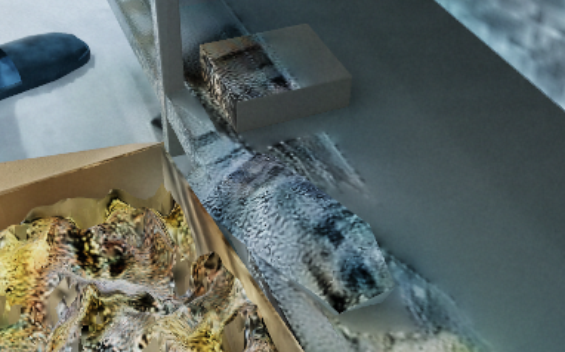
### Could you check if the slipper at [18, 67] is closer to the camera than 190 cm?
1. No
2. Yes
2. Yes

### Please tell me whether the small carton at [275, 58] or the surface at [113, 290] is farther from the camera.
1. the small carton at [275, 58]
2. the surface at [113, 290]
1. the small carton at [275, 58]

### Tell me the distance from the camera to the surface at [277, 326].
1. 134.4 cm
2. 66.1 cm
2. 66.1 cm

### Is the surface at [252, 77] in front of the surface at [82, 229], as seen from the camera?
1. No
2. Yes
1. No

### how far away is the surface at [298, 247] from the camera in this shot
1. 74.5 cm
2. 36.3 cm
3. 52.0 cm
1. 74.5 cm

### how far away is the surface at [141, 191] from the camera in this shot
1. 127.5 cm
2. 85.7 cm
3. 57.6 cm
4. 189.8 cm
2. 85.7 cm

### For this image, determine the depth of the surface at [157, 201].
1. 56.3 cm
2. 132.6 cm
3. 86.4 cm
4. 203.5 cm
3. 86.4 cm

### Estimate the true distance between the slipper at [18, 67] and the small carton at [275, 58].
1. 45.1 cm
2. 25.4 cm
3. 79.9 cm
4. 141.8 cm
1. 45.1 cm

